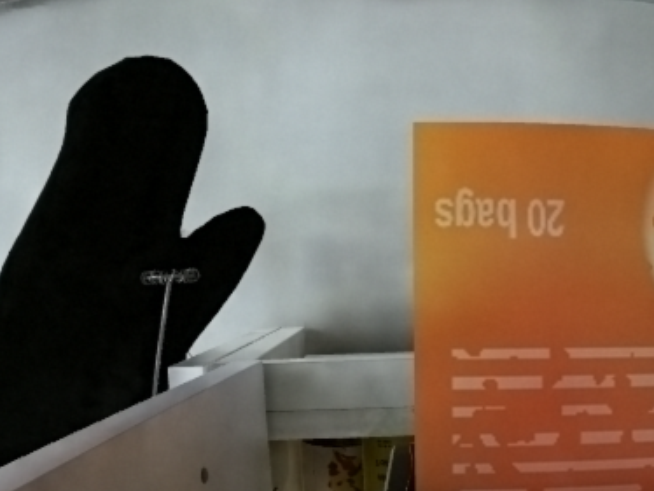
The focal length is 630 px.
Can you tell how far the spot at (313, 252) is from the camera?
27.5 inches
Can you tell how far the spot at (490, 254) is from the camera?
4.7 inches
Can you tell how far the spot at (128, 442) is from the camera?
7.8 inches
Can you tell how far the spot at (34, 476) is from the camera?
5.8 inches
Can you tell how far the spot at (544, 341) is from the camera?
4.6 inches
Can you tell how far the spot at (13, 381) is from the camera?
13.3 inches
